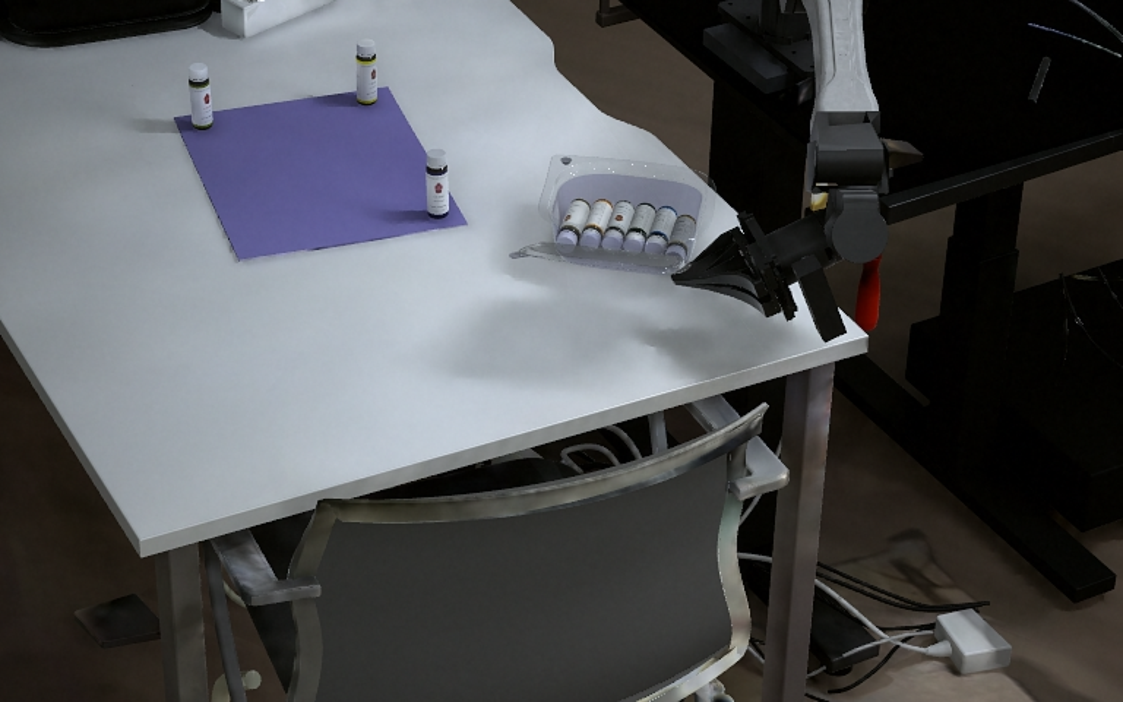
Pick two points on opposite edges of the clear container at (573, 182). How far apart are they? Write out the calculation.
Actual size ≈ 18.5 cm
Edge pixels: (538, 205), (708, 225)
Size in pixels = √((708 - 538)² + (225 - 205)²) = 171 px
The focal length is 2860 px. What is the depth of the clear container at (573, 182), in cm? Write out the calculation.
Depth = focal length × actual size / size in pixels = 2860 × 18.5 / 171 = 309.4 cm
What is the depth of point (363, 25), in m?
3.549
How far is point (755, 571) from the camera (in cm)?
377.4
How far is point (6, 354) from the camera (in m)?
4.253
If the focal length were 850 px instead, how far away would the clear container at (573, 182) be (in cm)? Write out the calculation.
Depth = focal length × actual size / size in pixels = 850 × 18.5 / 171 = 92.0 cm
